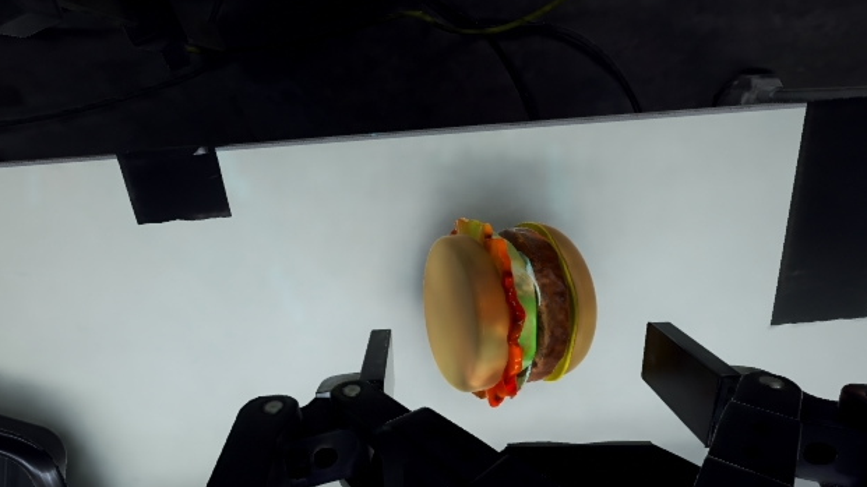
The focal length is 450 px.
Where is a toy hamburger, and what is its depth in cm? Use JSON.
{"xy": [494, 314], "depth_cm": 16.0}
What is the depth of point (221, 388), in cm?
26.5
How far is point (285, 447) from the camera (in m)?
0.10
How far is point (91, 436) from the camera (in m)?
0.28
